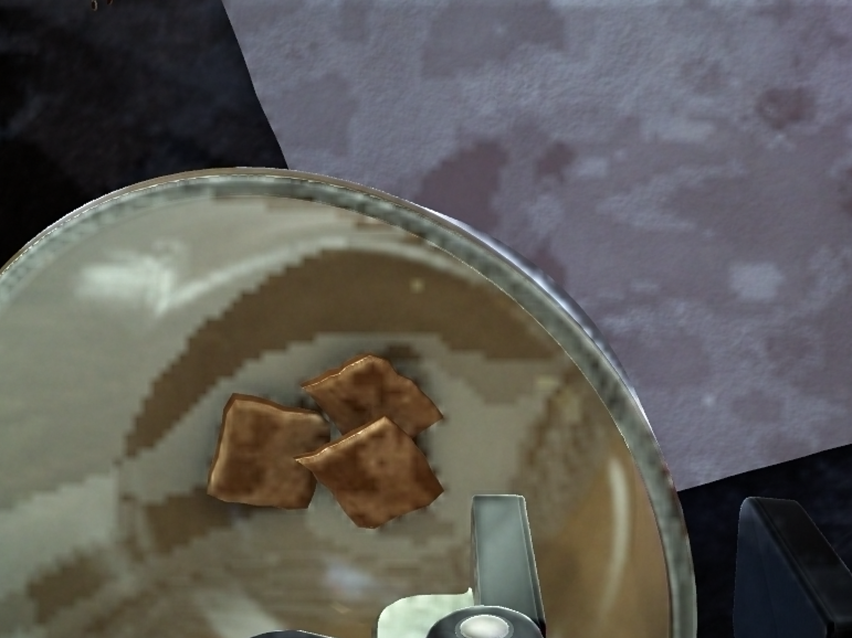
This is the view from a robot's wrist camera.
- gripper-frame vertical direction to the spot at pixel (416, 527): Down.
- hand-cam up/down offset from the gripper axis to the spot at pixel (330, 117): 5.5 cm up.
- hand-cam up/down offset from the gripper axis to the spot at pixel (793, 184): 4.6 cm up.
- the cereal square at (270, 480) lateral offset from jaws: 5.8 cm left.
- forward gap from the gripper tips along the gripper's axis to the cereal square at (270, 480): 5.3 cm.
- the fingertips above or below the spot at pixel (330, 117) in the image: Below.
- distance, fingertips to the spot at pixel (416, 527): 6.3 cm.
